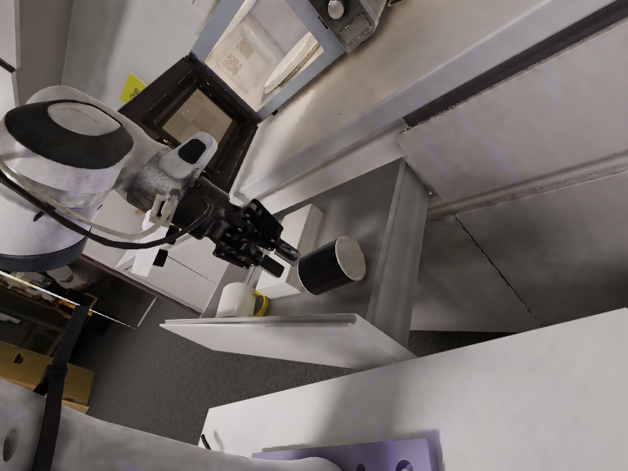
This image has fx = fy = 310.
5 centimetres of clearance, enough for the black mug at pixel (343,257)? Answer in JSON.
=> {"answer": false}
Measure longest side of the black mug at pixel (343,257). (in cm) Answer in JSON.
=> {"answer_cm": 12.1}
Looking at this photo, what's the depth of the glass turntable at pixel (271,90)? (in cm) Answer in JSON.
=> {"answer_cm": 78.9}
